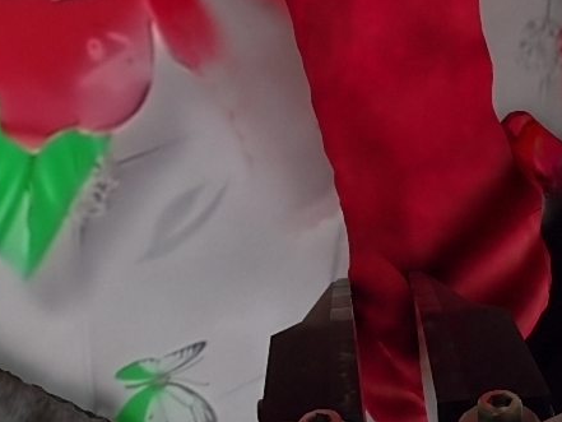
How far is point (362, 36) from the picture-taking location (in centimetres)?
12.4

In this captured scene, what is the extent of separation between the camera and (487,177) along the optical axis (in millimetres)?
136

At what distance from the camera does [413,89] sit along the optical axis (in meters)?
0.129

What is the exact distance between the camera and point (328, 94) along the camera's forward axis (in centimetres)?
12.7

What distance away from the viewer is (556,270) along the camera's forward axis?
29.2 cm
